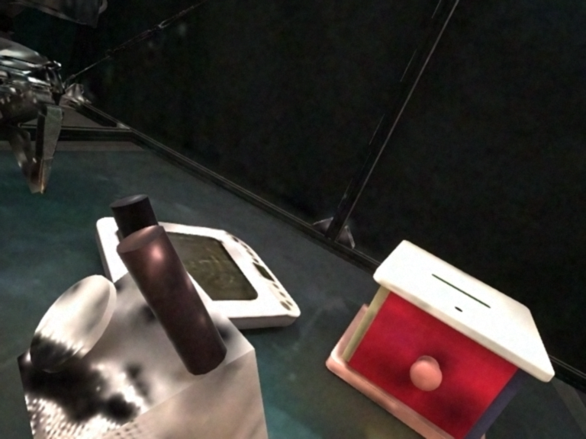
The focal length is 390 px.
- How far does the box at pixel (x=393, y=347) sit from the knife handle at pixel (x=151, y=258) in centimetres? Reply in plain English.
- Straight-line distance, the knife handle at pixel (x=151, y=258) to the box at pixel (x=393, y=347): 27.5 centimeters.
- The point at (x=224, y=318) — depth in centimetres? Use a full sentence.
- The distance between the lens and the point at (x=224, y=318) is 15.6 centimeters.
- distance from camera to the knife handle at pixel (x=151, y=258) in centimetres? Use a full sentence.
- In camera coordinates, the knife handle at pixel (x=151, y=258) has a depth of 11.9 centimeters.
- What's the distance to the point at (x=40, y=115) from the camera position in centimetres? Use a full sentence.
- Along the camera's viewing axis, the point at (x=40, y=115) is 31.5 centimeters out.
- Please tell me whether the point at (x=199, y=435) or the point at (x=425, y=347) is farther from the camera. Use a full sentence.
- Between the point at (x=199, y=435) and the point at (x=425, y=347), the object deeper in the scene is the point at (x=425, y=347).
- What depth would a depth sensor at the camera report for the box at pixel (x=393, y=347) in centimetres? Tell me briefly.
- The box at pixel (x=393, y=347) sits 33.9 centimeters from the camera.
